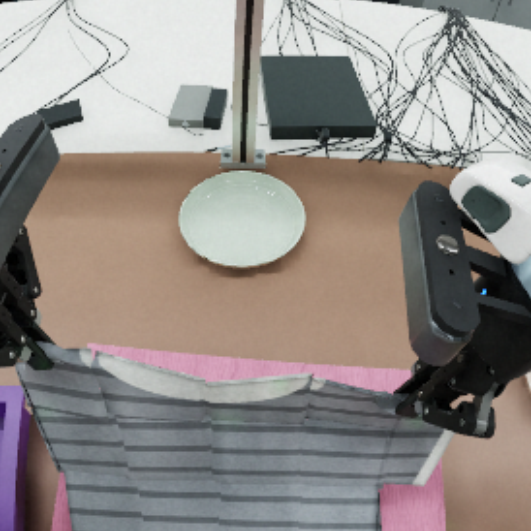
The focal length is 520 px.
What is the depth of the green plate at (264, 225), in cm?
83.0
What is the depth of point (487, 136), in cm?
106.5
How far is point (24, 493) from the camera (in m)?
0.53
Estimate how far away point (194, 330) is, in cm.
69.8
